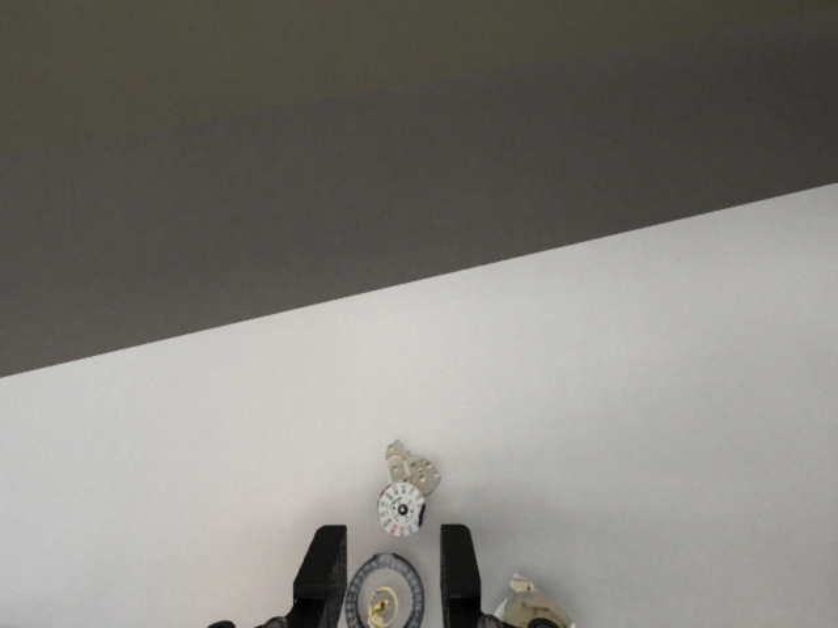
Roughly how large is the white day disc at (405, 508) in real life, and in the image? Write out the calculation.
Real span ≈ 1.7 cm
Edge pixels: (377, 508), (425, 508)
Span in pixels = 425 - 377 = 48 px
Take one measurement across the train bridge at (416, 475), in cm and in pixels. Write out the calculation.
Real span ≈ 2.1 cm
Edge pixels: (386, 459), (437, 486)
Span in pixels = √((437 - 386)² + (486 - 459)²) = 58 px
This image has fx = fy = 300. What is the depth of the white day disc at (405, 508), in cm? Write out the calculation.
Depth = focal length · real span / span in pixels = 300 · 1.7 / 48 = 10.6 cm
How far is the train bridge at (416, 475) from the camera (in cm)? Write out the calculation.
Depth = focal length · real span / span in pixels = 300 · 2.1 / 58 = 10.9 cm
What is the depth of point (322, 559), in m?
0.073
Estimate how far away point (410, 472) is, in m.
0.111
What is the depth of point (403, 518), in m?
0.106
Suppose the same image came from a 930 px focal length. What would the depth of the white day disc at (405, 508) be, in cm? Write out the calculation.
Depth = focal length · real span / span in pixels = 930 · 1.7 / 48 = 32.9 cm
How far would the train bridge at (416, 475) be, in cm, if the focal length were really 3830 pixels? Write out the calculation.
Depth = focal length · real span / span in pixels = 3830 · 2.1 / 58 = 138.7 cm
